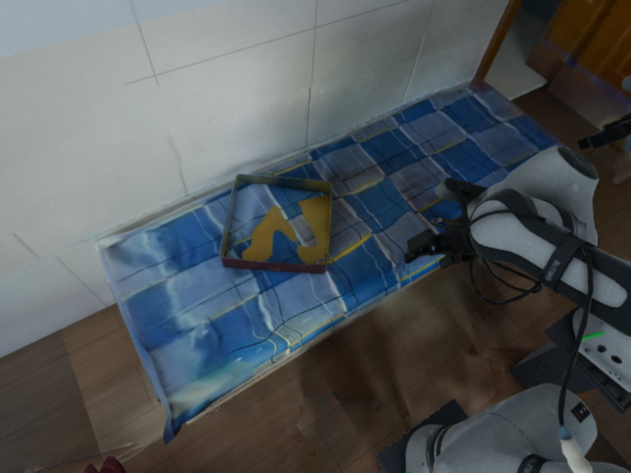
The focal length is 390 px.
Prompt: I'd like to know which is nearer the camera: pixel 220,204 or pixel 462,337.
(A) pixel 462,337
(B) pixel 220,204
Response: (B)

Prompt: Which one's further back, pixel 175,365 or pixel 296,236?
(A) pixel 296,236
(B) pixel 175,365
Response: (A)

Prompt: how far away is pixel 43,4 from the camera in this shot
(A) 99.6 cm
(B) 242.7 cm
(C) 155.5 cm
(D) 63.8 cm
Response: (D)

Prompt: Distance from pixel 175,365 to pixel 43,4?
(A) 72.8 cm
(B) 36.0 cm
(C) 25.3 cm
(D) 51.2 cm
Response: (A)

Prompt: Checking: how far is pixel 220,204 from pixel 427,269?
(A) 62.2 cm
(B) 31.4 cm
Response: (A)

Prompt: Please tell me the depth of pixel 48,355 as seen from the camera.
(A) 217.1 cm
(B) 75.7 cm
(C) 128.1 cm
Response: (C)

